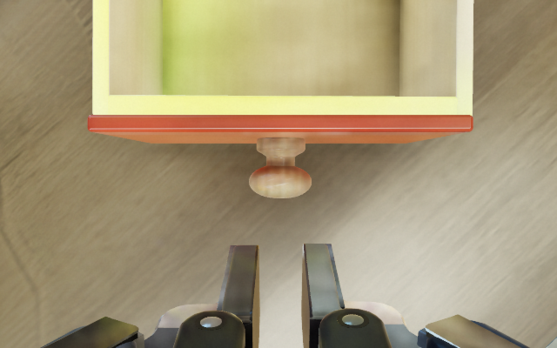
| TCP delta to the spot at column 15, row 139 | 12.3 centimeters left, 1.1 centimeters up, 12.3 centimeters forward |
| fingertip-to-spot at column 83, row 152 distance | 15.2 centimeters |
| axial distance tip to the spot at column 387, row 151 | 12.2 centimeters |
| TCP aim correction toward the spot at column 387, row 151 | 5.0 centimeters right, 0.5 centimeters up |
